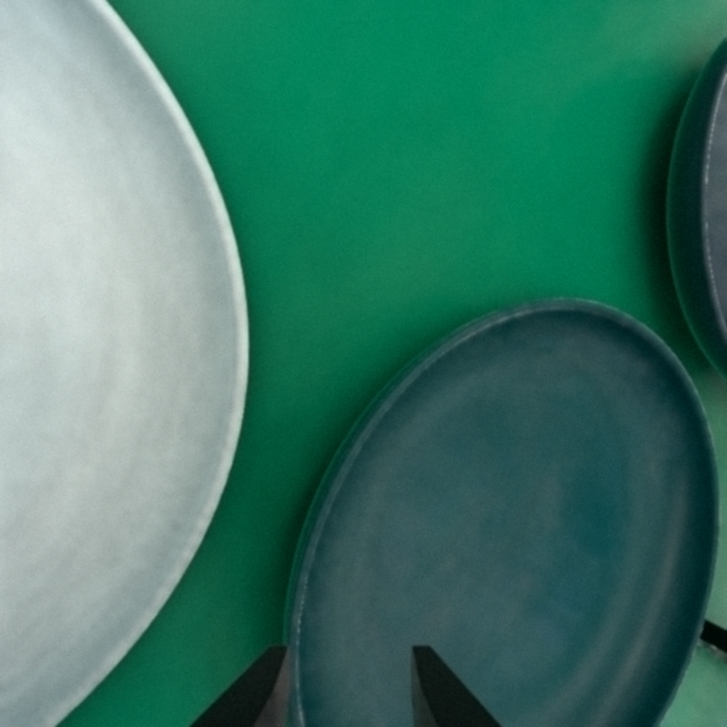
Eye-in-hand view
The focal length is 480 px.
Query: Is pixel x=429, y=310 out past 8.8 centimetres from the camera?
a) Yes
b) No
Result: a)
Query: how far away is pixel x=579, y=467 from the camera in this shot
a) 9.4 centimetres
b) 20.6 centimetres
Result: b)
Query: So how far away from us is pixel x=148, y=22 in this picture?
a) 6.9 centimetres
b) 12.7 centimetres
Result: b)
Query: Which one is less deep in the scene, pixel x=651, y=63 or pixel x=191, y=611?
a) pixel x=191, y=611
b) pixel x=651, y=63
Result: a)
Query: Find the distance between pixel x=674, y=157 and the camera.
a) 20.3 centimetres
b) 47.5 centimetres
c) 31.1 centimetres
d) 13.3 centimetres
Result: a)
